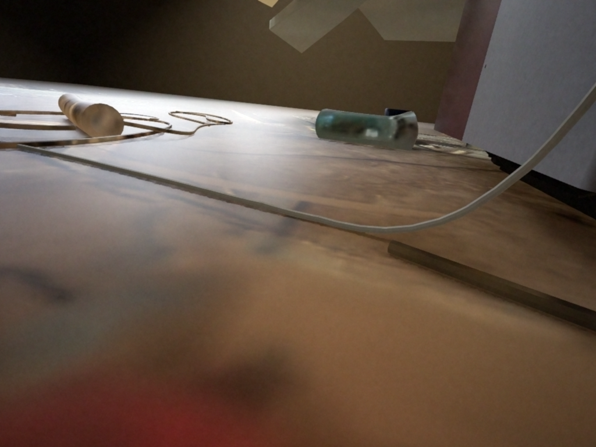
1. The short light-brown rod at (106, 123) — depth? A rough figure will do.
18 inches
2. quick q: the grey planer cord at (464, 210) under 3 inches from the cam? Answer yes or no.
no
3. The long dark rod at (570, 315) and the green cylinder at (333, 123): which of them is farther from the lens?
the green cylinder
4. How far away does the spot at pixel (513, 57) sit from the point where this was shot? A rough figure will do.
11 inches
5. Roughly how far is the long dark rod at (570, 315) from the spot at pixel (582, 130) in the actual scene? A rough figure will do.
4 inches
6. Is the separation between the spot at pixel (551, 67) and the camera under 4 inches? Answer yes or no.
no
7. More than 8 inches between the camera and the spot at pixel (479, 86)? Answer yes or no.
yes
